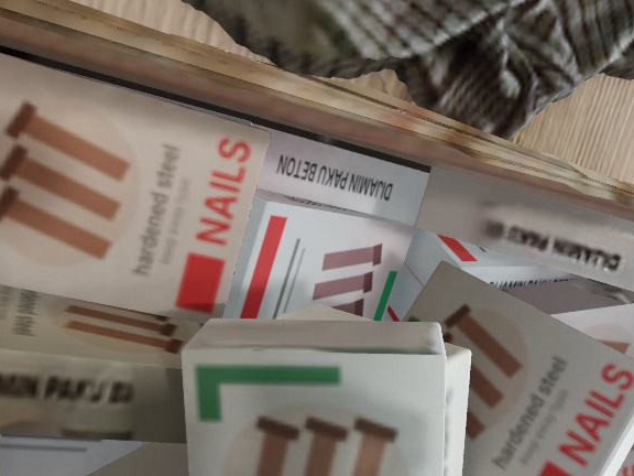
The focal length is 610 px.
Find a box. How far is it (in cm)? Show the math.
Location: (142, 239)
Edge pixels: (56, 295), (112, 84)
Apparent size = sqrt((112 - 56)**2 + (295 - 84)**2) = 218 px
Physical size ~ 6.7 cm
Depth = focal length * physical size / apparent size = 610 * 6.7 / 218 = 18.7 cm
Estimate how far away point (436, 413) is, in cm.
15.7
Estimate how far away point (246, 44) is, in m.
0.303
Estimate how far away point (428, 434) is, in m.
0.158
